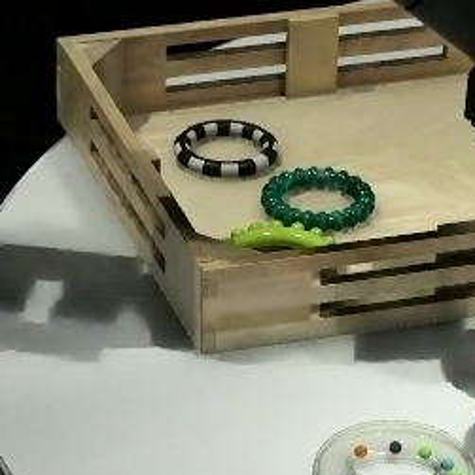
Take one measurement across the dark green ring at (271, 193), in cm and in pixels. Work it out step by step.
Real size ~ 6.4 cm
Opposite edges: (261, 199), (374, 199)
Apparent size = 374 - 261 = 113 px
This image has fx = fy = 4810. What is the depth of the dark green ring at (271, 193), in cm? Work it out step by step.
Distance = focal length * real size / apparent size = 4810 * 6.4 / 113 = 272.4 cm
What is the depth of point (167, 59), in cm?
280.2
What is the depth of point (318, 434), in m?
2.52
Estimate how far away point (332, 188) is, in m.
2.75
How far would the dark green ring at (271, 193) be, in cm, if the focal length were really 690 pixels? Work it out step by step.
Distance = focal length * real size / apparent size = 690 * 6.4 / 113 = 39.1 cm
